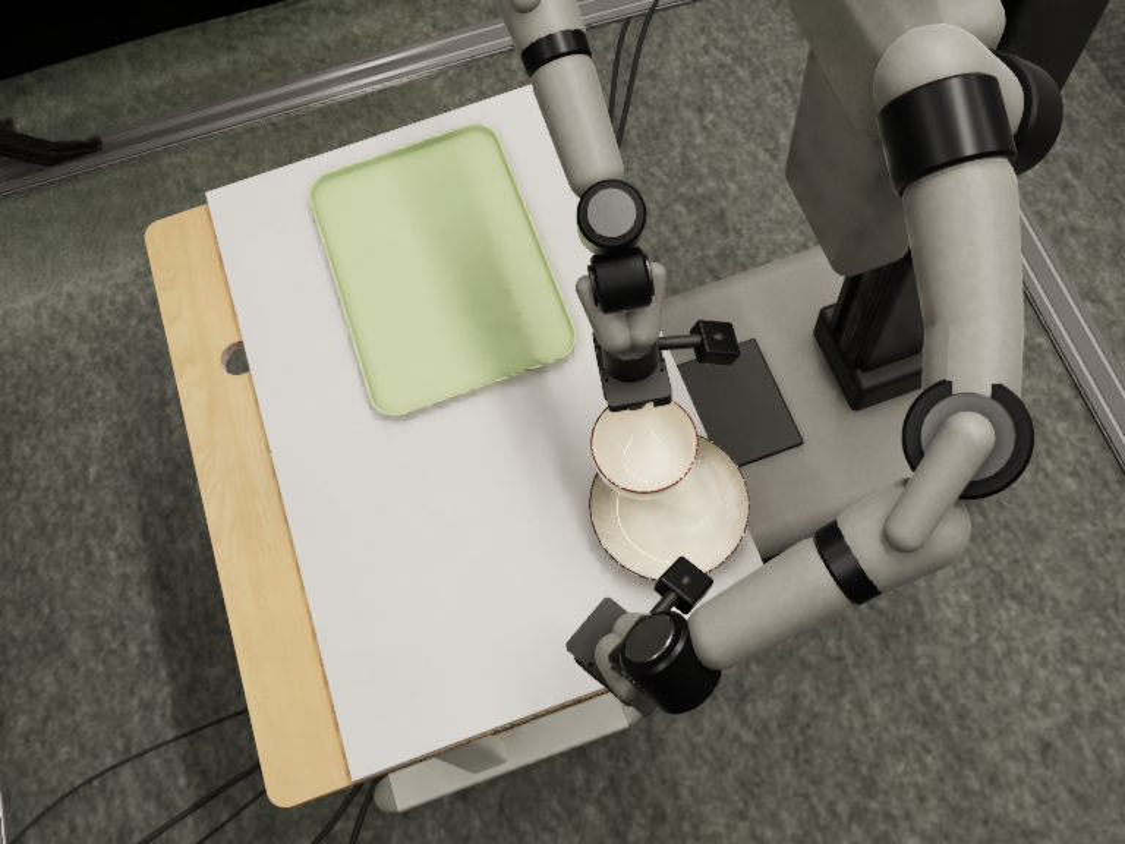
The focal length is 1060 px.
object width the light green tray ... 0.27 m
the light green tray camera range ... 1.37 m
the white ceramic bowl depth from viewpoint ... 1.19 m
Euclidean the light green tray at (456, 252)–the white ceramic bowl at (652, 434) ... 0.38 m
